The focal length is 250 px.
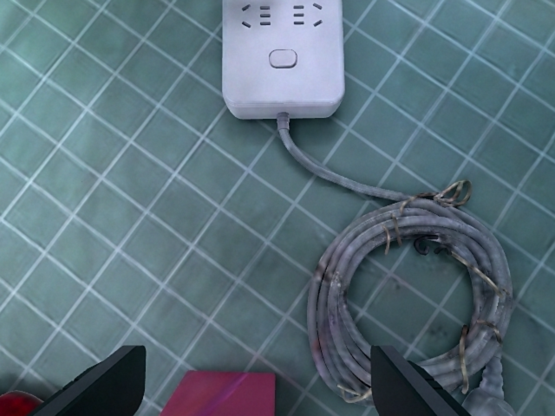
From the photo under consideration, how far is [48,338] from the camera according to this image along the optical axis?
0.661 ft

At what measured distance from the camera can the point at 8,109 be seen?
21.5cm

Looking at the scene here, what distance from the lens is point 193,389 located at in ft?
0.57

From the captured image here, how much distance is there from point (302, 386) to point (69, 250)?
0.22 metres

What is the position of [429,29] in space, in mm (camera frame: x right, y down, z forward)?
(134, -157, 217)

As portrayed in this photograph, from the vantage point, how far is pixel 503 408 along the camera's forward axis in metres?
0.17

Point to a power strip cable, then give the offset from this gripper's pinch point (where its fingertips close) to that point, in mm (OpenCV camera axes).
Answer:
(329,177), offset (49, -87, 102)

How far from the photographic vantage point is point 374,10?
21.9cm

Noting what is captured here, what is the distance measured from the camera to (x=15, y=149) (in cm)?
21.3

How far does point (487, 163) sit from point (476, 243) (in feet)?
0.24

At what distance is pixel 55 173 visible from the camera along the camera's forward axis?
0.21m

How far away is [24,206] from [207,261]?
0.536ft

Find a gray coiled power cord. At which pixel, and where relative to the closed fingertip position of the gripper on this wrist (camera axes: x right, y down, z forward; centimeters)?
(401, 215), offset (10.3, -5.6, 9.1)

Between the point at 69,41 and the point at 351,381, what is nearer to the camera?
the point at 351,381

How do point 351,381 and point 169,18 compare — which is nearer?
point 351,381

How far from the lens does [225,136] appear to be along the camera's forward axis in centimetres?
21.2

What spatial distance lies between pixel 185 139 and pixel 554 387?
0.36 m

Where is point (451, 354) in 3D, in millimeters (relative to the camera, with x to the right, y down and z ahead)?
(135, 114, 191)
